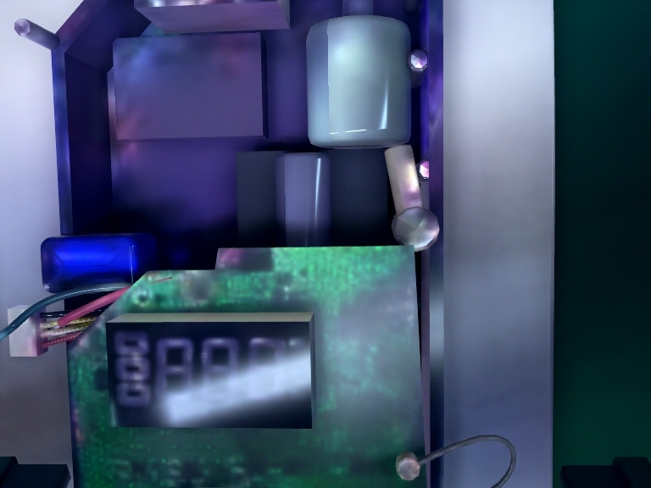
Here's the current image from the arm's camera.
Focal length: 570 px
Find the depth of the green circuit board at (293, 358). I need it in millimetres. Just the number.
123
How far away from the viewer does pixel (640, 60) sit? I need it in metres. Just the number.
0.169
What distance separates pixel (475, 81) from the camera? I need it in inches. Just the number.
6.5
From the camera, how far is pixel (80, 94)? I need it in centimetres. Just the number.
15.5
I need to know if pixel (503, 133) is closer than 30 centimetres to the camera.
yep
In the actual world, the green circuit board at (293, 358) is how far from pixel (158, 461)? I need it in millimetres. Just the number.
46
